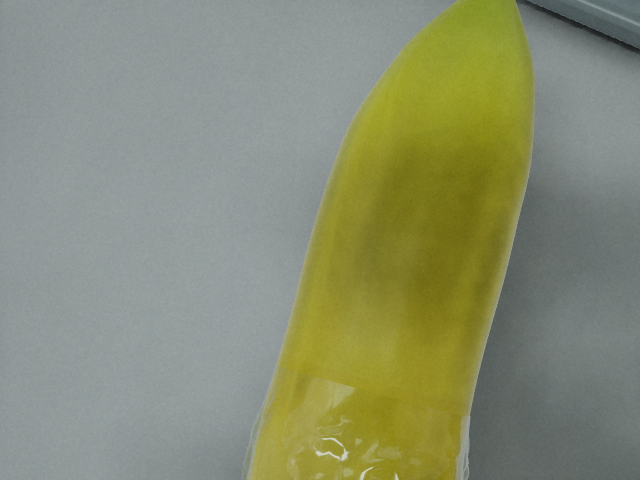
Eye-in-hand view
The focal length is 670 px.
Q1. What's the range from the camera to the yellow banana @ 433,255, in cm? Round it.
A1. 10 cm

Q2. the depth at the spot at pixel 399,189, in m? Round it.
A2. 0.10 m

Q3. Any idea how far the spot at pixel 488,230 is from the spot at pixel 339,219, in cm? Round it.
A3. 2 cm

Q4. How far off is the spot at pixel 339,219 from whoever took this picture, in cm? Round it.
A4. 10 cm

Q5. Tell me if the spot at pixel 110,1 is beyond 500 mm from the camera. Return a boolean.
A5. False

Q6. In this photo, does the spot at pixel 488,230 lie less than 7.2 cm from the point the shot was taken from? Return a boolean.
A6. False

